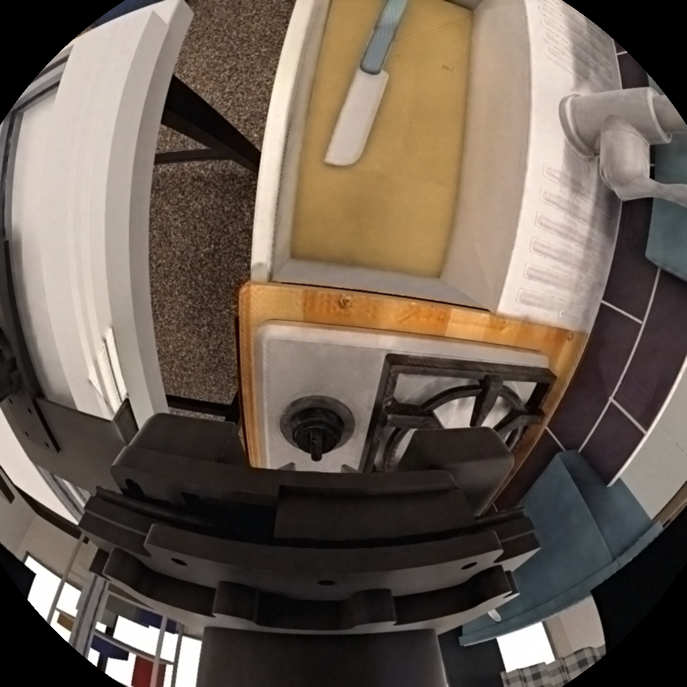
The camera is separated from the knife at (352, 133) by 190 mm.
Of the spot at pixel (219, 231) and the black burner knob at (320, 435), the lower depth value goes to the black burner knob at (320, 435).
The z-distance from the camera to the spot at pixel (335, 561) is 26 mm.
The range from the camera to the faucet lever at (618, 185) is 85 mm.
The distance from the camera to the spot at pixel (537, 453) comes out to 223 mm.
